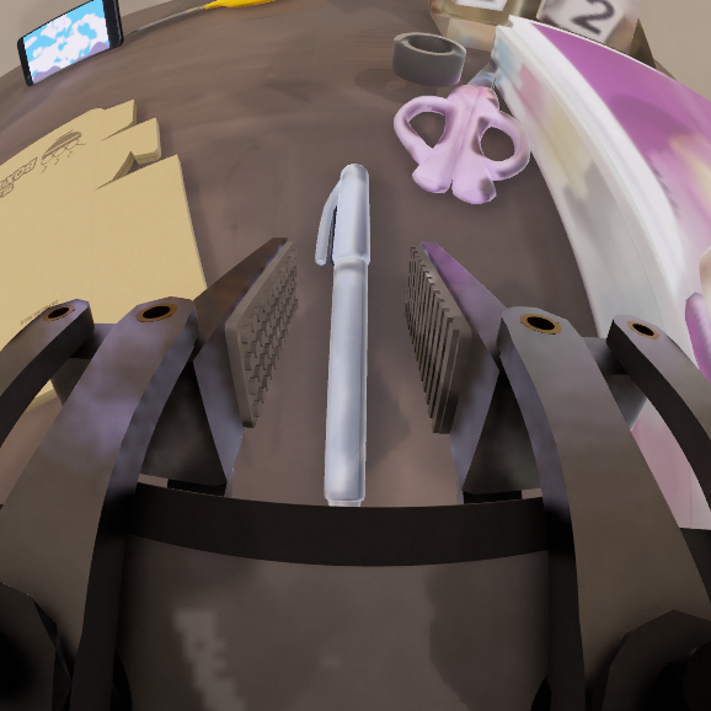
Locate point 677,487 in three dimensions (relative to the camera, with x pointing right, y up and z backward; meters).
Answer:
(0.098, -0.042, -0.075)

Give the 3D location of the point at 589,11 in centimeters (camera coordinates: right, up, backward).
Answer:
(21.0, 30.5, -16.5)

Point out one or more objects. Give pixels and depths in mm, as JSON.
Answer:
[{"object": "pale pen", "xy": [349, 470], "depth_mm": 99}, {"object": "pink scissors", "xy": [463, 107], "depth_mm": 160}, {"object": "black phone", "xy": [102, 30], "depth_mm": 213}, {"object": "small grey tape roll", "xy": [418, 51], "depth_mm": 142}]

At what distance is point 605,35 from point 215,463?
0.421 m

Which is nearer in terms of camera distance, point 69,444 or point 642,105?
point 69,444

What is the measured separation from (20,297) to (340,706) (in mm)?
202

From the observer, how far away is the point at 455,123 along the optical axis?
0.154 meters

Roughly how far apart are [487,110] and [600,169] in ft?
0.284

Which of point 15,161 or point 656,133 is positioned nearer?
point 656,133

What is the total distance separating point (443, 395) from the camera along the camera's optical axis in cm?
6.0

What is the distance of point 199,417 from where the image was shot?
0.046 meters

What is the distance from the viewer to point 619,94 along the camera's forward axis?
0.125 m

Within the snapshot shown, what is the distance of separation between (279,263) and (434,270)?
0.118 feet

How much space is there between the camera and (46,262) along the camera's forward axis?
12.8 centimetres

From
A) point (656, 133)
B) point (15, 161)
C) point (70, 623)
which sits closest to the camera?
point (70, 623)

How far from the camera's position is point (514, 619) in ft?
0.057

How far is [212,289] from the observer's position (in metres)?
0.063

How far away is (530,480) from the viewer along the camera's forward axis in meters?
0.052
